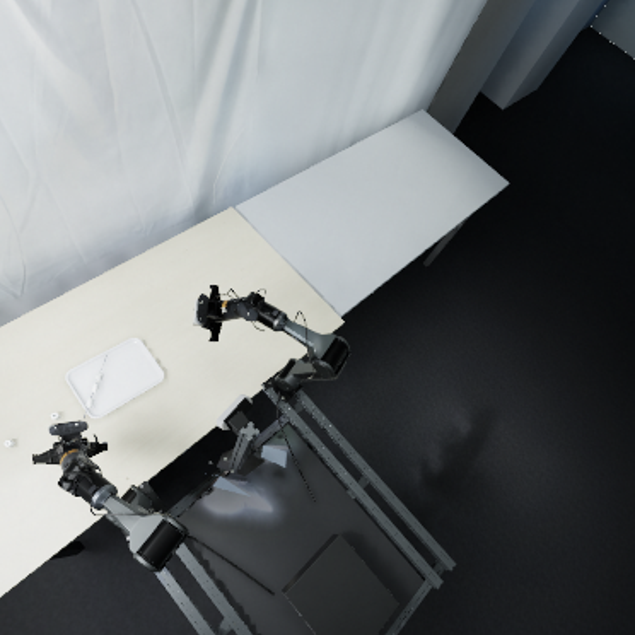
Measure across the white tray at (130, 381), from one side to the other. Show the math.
Physical size ≈ 19.1 cm
Opposite edges: (101, 353), (129, 401)
Size in pixels = √((129 - 101)² + (401 - 353)²) = 56 px
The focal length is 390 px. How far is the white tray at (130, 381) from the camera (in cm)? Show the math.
Depth = focal length × physical size / size in pixels = 390 × 19.1 / 56 = 133.0 cm
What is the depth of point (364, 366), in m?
2.37
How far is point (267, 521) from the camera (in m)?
1.23
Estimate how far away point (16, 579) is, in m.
1.03
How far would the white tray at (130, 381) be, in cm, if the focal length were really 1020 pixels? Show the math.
Depth = focal length × physical size / size in pixels = 1020 × 19.1 / 56 = 347.9 cm
